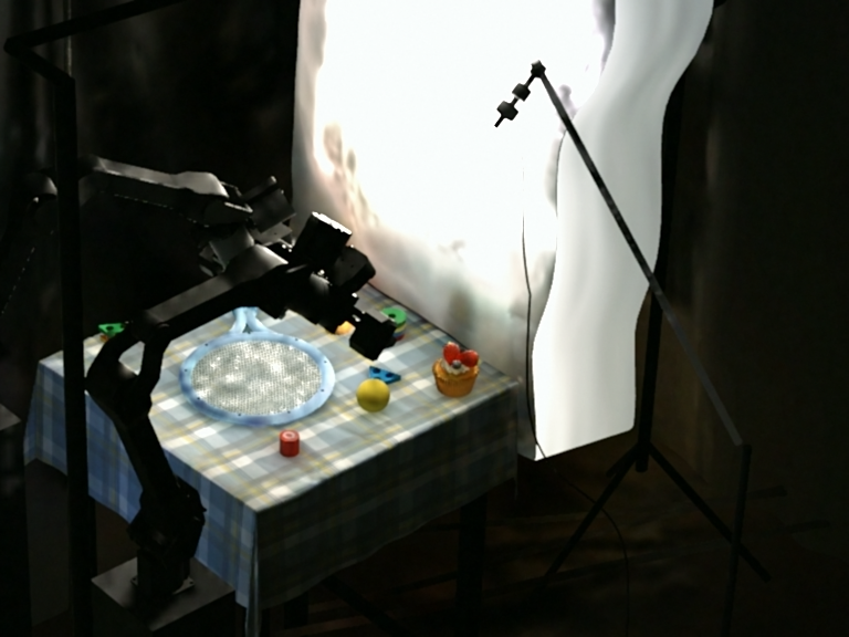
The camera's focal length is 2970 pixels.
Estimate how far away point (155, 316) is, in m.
3.772
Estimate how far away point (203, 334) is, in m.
4.520
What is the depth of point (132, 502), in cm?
438.1
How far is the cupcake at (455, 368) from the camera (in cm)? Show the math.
Physical span: about 7.5 cm
Opposite edges: (445, 395), (463, 348)
Apparent span = sqrt((463 - 445)^2 + (395 - 348)^2) = 50 px
Distance = focal length * physical span / apparent span = 2970 * 7.5 / 50 = 445.5 cm
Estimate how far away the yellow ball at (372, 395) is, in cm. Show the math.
Physical span: about 5.0 cm
Opposite edges: (355, 395), (390, 395)
Apparent span = 390 - 355 = 35 px
Distance = focal length * physical span / apparent span = 2970 * 5.0 / 35 = 424.3 cm
